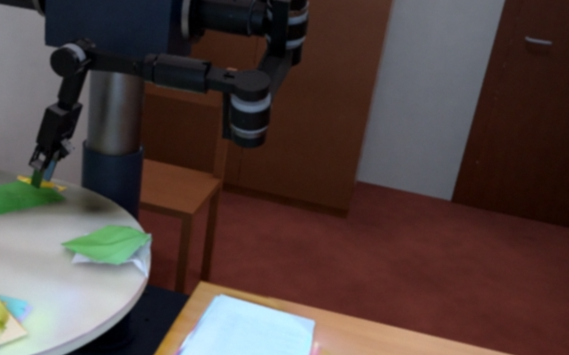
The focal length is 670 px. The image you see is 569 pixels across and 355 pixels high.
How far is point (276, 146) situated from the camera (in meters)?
3.47

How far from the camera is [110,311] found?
1.19 metres

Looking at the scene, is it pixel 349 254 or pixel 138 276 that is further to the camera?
pixel 349 254

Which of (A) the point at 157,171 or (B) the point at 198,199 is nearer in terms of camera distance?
(B) the point at 198,199

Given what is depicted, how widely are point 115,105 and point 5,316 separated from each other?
62.3 centimetres

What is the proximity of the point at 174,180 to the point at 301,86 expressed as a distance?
3.539 ft

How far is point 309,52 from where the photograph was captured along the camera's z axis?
3273 mm

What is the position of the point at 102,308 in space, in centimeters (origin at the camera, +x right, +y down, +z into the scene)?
(-33.1, 23.9, 119.6)

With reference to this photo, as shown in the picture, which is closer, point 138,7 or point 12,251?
point 12,251

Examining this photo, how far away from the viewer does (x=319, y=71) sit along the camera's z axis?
129.73 inches

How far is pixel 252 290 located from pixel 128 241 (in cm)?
141.3

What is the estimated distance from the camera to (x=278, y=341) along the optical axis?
1244 mm

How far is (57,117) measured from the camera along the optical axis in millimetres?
1414

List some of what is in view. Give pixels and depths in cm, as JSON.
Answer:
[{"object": "green sheet", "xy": [13, 194], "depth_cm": 155.3}]

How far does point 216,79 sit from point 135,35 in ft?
0.96

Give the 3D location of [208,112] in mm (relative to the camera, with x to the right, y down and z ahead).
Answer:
(-396, -342, 3478)

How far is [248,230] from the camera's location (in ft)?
10.65

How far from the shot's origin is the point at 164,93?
2515 millimetres
